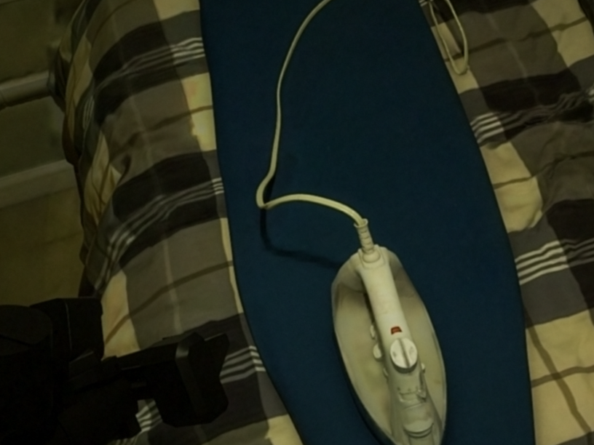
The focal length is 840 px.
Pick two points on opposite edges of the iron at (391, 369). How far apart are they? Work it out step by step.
Physical size ~ 11.1 cm
Edge pixels: (347, 384), (441, 353)
Apparent size = sqrt((441 - 347)**2 + (384 - 353)**2) = 99 px
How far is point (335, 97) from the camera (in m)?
1.227
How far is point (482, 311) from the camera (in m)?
1.010
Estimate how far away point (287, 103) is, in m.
1.222
